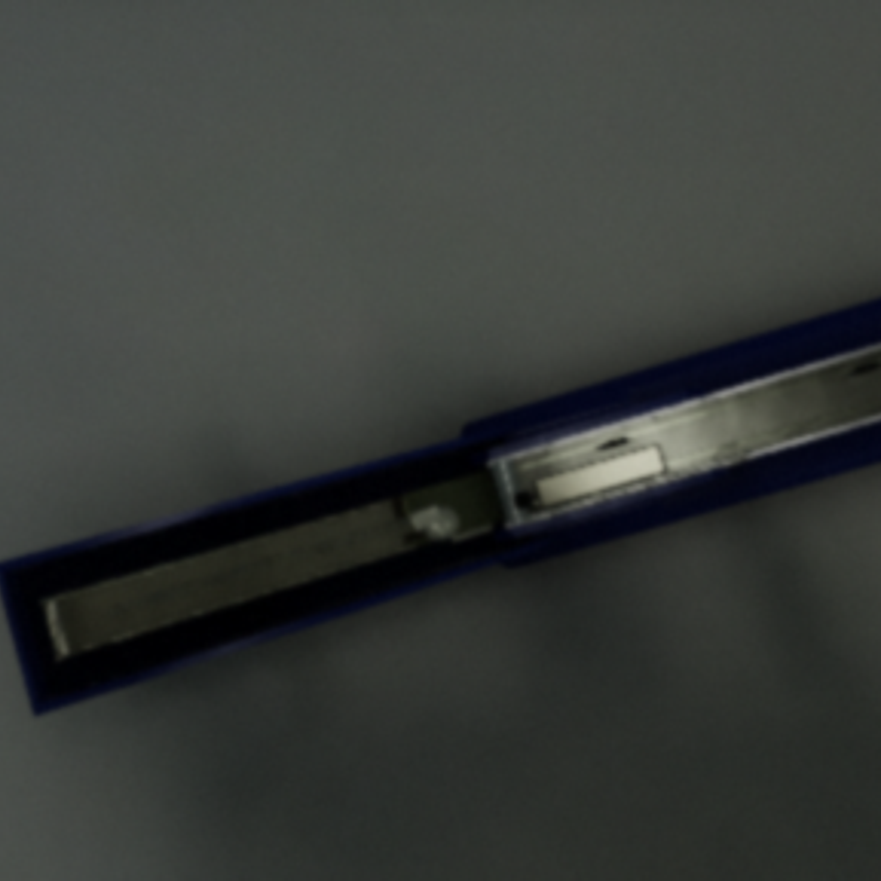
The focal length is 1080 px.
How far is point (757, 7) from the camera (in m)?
0.256
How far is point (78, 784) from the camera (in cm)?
26.4
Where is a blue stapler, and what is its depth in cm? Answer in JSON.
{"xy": [341, 536], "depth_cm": 22.3}
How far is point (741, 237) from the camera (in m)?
0.254
